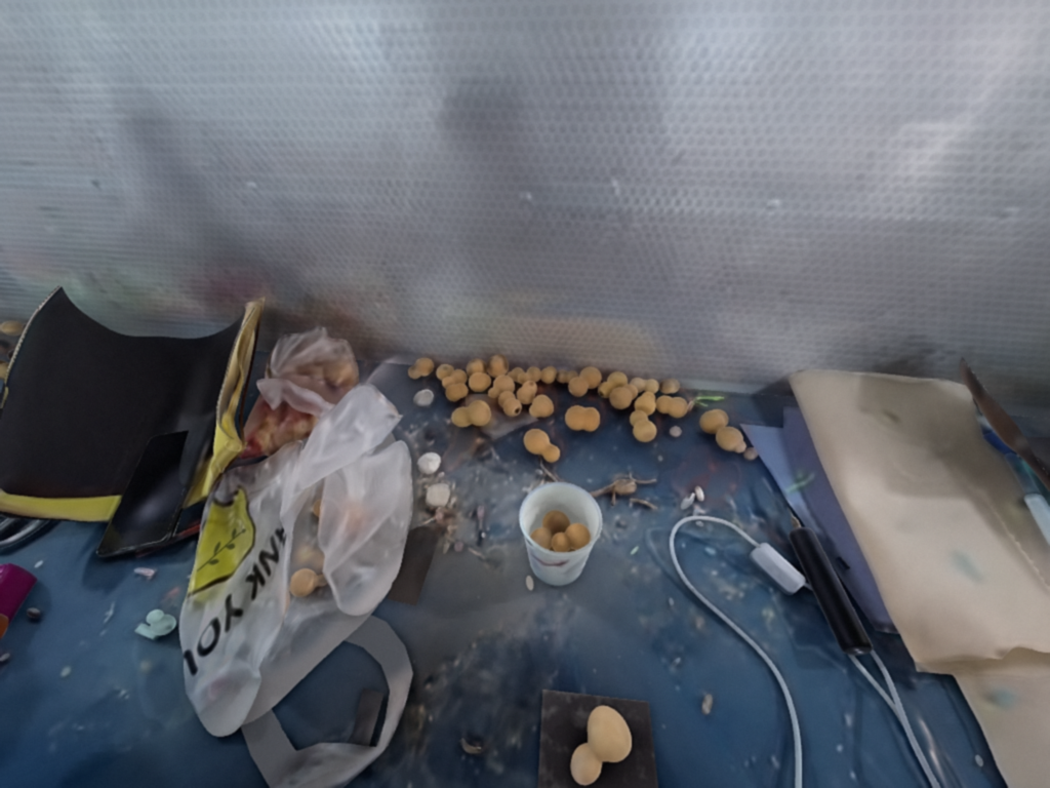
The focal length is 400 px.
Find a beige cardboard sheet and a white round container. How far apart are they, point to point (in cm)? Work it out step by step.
Beige cardboard sheet: at (923, 440), depth ~ 48.2 cm
White round container: at (541, 502), depth ~ 38.3 cm
Gap in the image plane ~ 46.2 cm
Depth gap = 48.2 - 38.3 = 9.9 cm
Distance = sqrt(gap in the image plane**2 + depth gap**2) = sqrt(46.2**2 + 9.9**2) = 47.2 cm
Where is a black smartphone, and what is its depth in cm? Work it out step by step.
Location: (149, 524)
Opposite edges: (130, 551), (188, 430)
Apparent size = sqrt((188 - 130)**2 + (551 - 430)**2) = 134 px
True size ~ 14.4 cm
Distance from the camera = focal length * true size / apparent size = 400 * 14.4 / 134 = 43.0 cm
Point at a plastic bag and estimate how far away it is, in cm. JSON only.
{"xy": [231, 658], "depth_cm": 31.8}
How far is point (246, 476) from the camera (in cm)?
43.9
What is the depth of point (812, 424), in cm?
49.6
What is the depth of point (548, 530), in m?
0.371
